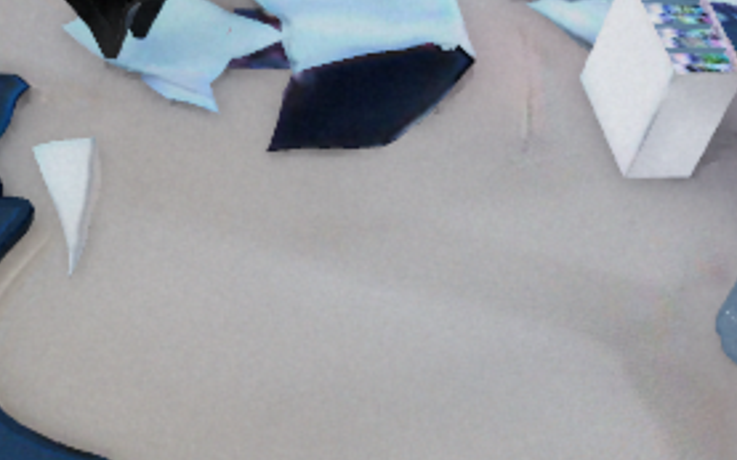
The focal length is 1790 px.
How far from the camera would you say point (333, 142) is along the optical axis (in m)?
1.360

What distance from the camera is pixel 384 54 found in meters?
1.428

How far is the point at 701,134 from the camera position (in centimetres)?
139.2

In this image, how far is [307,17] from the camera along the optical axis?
4.691 feet

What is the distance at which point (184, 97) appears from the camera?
1.354 metres

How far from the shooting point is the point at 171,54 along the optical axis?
4.533ft

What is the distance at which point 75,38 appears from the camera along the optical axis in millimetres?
1375

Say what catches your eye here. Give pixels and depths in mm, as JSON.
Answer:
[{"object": "large pale blue scrap", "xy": [368, 27], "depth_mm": 1441}, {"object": "white triangular scrap", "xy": [70, 190], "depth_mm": 1278}]
